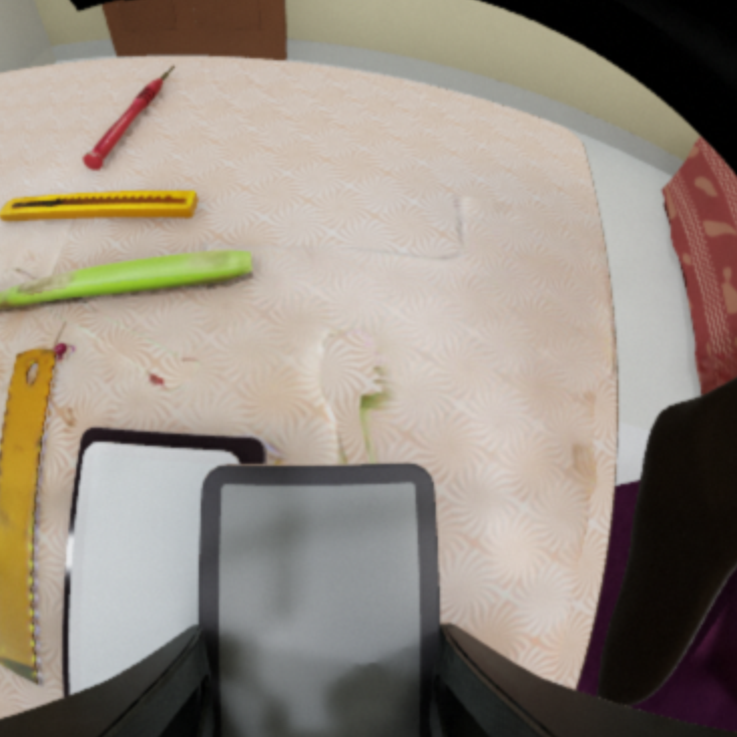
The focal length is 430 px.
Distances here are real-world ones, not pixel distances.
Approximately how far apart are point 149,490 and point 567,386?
16.9 cm

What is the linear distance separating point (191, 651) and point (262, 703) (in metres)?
0.023

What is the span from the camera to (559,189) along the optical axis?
230 millimetres

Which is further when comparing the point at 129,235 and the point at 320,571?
the point at 129,235

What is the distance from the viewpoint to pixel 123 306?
0.167m

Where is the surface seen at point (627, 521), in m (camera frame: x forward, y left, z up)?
(0.311, -0.225, -0.130)

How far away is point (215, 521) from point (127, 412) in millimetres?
88

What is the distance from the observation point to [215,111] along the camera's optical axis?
0.228 metres

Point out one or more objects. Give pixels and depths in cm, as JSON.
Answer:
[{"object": "yellow serrated blade", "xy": [23, 418], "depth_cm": 13.8}, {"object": "grey phone", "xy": [330, 663], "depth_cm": 7.8}, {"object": "green toothbrush", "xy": [71, 282], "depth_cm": 15.6}, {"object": "red screwdriver", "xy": [105, 147], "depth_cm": 19.6}, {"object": "yellow box cutter", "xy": [127, 205], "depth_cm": 17.9}]

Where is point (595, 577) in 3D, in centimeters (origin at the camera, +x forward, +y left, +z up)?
(14.5, -9.4, -8.4)

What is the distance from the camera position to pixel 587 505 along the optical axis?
0.514 feet

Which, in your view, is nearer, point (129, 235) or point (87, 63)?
point (129, 235)

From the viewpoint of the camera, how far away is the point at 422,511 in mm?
94

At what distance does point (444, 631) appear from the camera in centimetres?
8.2

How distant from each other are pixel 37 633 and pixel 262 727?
0.366 feet

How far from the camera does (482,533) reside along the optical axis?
0.487 ft

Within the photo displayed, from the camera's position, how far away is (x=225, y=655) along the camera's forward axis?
75 mm
